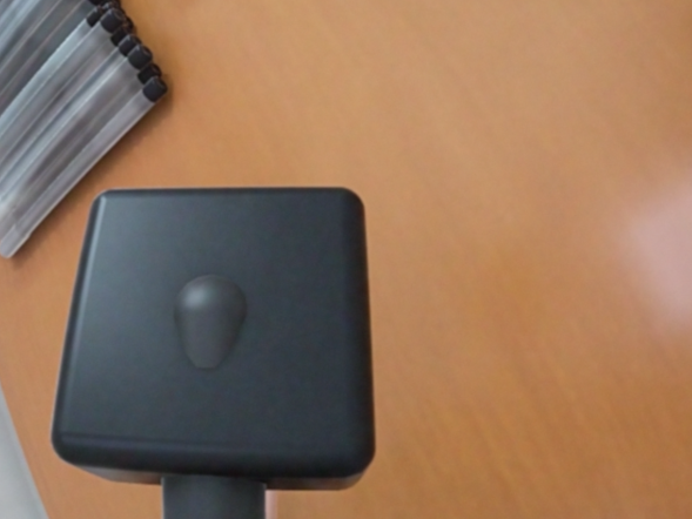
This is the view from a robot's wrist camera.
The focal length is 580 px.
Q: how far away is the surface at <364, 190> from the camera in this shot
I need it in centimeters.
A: 19.8 cm
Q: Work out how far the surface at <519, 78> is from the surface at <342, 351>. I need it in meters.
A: 0.136 m
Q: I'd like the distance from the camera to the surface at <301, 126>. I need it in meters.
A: 0.210 m
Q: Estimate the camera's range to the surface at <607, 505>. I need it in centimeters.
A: 15.9 cm
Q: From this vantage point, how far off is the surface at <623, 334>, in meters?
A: 0.160 m
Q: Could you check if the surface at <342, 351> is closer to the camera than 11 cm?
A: Yes
